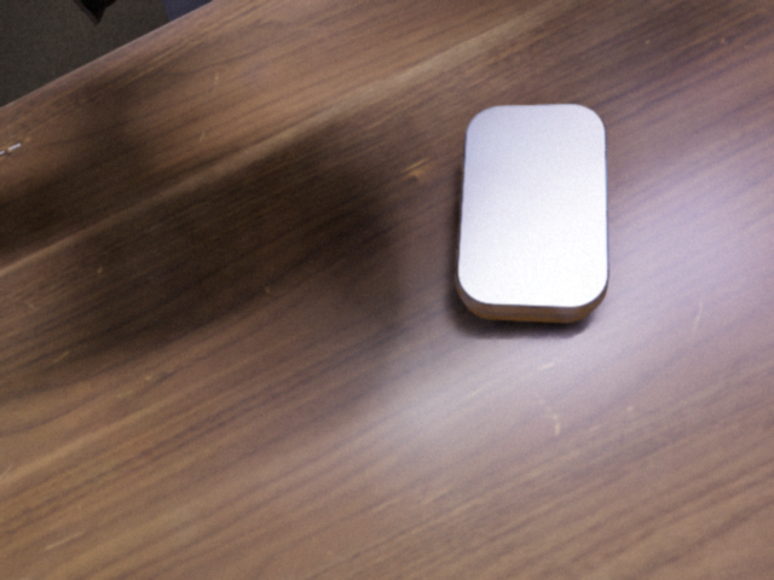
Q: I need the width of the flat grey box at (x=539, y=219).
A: 60 mm.
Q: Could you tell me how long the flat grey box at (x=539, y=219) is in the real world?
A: 97 mm.
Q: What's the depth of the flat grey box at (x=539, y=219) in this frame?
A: 242 mm.
